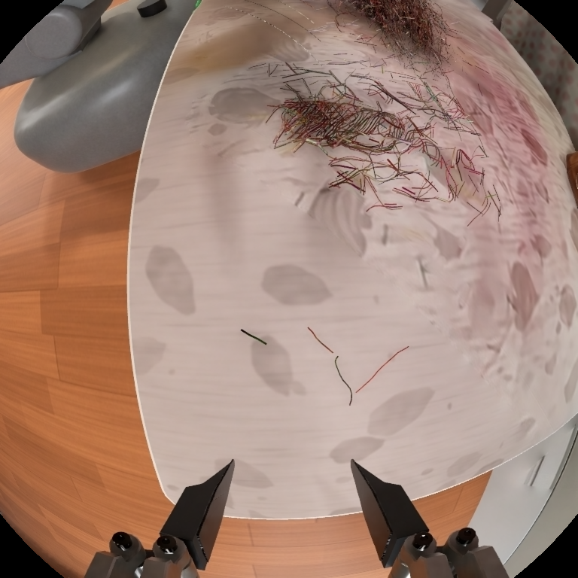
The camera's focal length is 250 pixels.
**I'd like the distance from the camera to the spot at pixel (229, 181).**
17.7 centimeters

**depth of the scattered short colored wires at pixel (405, 141)**
17.7 centimeters

**Give me the depth of the spot at pixel (200, 367).**
17.2 centimeters

**In the actual world, the scattered short colored wires at pixel (405, 141) is how far from the spot at pixel (201, 374)?**
25.3 centimeters

**From this vantage point, how far off is the spot at pixel (201, 374)?**
17.2 centimeters

**what is distance of the spot at pixel (351, 111) to the camera**
18.1 centimeters

